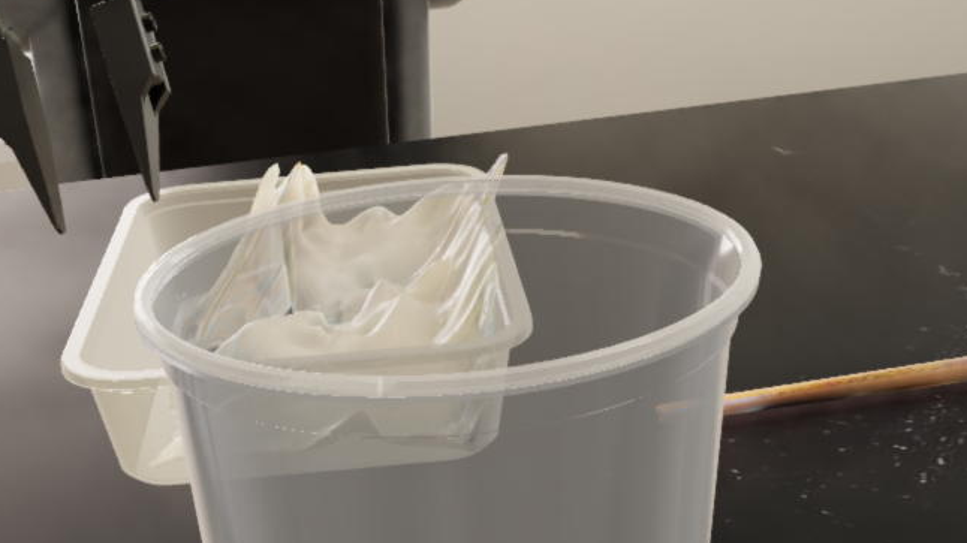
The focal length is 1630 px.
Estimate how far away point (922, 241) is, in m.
0.56
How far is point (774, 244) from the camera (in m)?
0.56
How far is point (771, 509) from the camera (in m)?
0.39
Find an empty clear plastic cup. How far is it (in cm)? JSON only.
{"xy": [442, 353], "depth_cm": 26.3}
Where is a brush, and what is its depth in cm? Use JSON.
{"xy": [821, 389], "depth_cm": 43.1}
